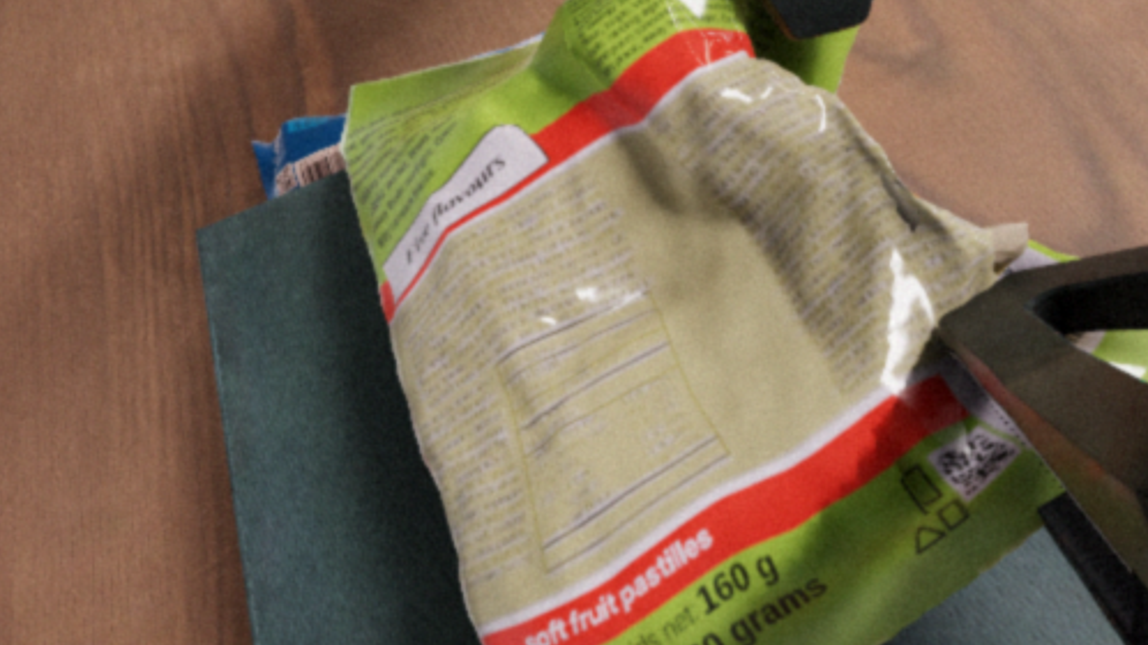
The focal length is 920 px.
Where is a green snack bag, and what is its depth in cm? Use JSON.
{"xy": [660, 427], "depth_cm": 16.0}
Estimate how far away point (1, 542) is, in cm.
34.9
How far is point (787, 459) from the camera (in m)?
0.146
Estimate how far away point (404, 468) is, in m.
0.234
